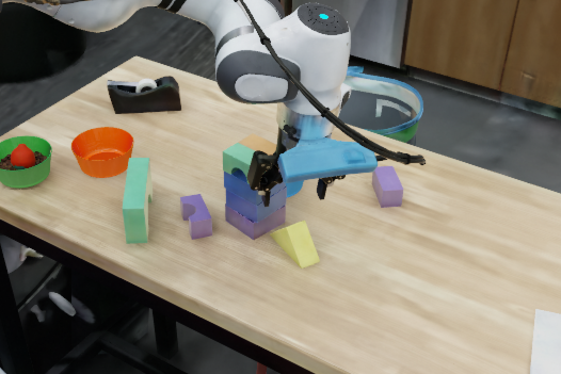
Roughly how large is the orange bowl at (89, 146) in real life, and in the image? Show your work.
Real size ≈ 11.8 cm
Edges: (73, 152), (132, 152)
Apparent size = 132 - 73 = 59 px
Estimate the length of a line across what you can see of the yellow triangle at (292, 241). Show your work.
Real size ≈ 7.3 cm
Edges: (287, 226), (303, 268)
Apparent size = sqrt((303 - 287)^2 + (268 - 226)^2) = 45 px
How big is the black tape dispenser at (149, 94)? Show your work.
Real size ≈ 14.8 cm
Edges: (109, 97), (180, 92)
Apparent size = sqrt((180 - 109)^2 + (97 - 92)^2) = 71 px
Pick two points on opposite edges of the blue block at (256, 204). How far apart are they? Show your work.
Real size ≈ 10.1 cm
Edges: (227, 206), (285, 204)
Apparent size = sqrt((285 - 227)^2 + (206 - 204)^2) = 58 px
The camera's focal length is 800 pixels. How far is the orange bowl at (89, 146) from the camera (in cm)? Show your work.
Depth = focal length * real size / apparent size = 800 * 11.8 / 59 = 160.0 cm
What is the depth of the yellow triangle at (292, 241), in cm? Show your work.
Depth = focal length * real size / apparent size = 800 * 7.3 / 45 = 129.8 cm
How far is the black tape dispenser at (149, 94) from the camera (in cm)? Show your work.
Depth = focal length * real size / apparent size = 800 * 14.8 / 71 = 166.8 cm
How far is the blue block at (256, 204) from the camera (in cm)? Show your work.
Depth = focal length * real size / apparent size = 800 * 10.1 / 58 = 139.3 cm
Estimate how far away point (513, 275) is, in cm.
130.5
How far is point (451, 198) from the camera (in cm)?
146.9
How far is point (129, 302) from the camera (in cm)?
222.9
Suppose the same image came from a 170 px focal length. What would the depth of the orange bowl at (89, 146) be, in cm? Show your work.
Depth = focal length * real size / apparent size = 170 * 11.8 / 59 = 34.0 cm
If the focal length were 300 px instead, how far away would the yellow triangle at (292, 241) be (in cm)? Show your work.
Depth = focal length * real size / apparent size = 300 * 7.3 / 45 = 48.7 cm
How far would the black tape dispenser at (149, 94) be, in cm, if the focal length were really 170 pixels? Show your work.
Depth = focal length * real size / apparent size = 170 * 14.8 / 71 = 35.4 cm
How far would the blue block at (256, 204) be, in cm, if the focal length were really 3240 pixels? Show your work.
Depth = focal length * real size / apparent size = 3240 * 10.1 / 58 = 564.2 cm
